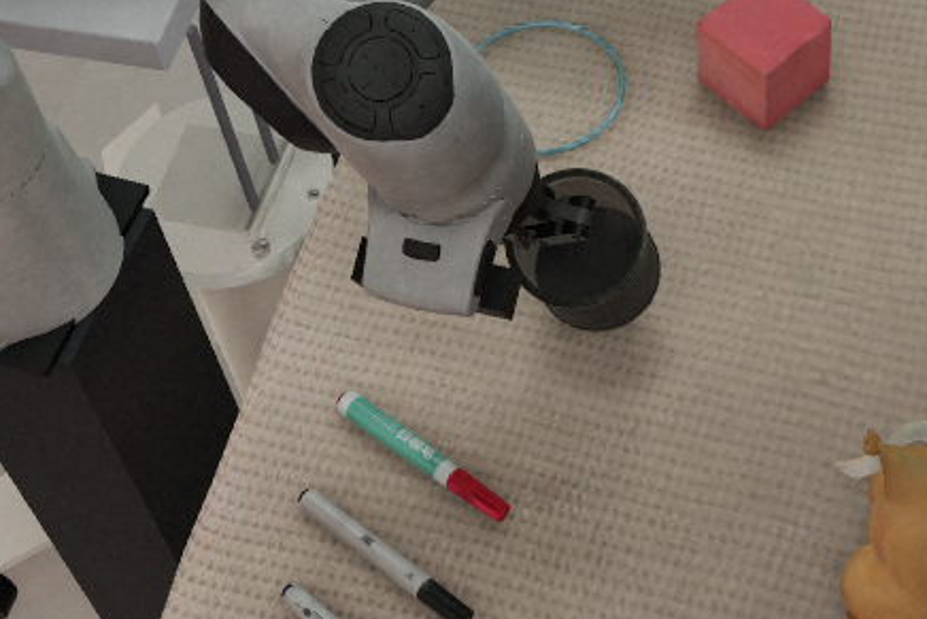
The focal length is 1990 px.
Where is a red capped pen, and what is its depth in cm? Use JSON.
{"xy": [422, 458], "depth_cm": 131.1}
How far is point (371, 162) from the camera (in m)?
0.979
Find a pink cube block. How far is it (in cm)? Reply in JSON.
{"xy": [783, 52], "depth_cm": 140.4}
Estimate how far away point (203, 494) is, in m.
1.696
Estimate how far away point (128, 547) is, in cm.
169.3
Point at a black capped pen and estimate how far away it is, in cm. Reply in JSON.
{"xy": [371, 549], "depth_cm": 127.7}
